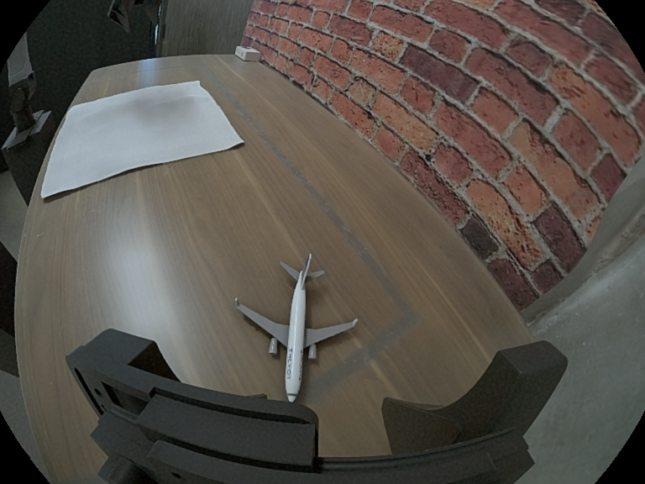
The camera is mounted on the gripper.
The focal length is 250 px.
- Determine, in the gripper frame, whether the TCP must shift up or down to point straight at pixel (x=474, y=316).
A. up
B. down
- B.
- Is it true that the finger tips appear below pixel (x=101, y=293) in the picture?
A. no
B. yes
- B.
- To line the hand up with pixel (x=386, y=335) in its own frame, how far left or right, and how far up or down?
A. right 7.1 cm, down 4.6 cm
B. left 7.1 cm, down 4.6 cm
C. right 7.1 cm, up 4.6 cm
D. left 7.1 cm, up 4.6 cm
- A.
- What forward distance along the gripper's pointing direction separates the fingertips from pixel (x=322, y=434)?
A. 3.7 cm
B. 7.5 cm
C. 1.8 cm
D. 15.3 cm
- A.
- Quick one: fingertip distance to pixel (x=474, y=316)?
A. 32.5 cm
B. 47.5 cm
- A.
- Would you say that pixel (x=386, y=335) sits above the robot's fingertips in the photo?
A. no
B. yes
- B.
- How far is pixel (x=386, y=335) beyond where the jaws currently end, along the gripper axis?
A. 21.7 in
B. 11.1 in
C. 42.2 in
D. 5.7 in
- D.
